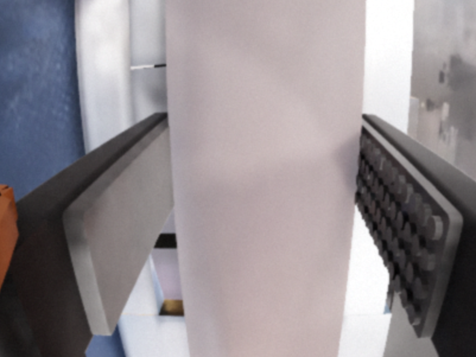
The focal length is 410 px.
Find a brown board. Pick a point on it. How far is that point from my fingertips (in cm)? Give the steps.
Where the fingertips would meet: pixel (264, 149), depth ≈ 10.9 cm
Brown board: pixel (281, 74), depth ≈ 8.7 cm
Ahead = object depth − fingertip depth = 8.7 − 10.9 = -2.2 cm
Right of the fingertips ≈ 0.4 cm
Down from the fingertips ≈ -1.3 cm
Distance = √(ahead² + right² + down²) = √((-2.2)² + 0.4² + (-1.3)²) = 2.6 cm
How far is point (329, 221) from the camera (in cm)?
10.1
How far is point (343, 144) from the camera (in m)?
0.093
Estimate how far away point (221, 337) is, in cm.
11.5
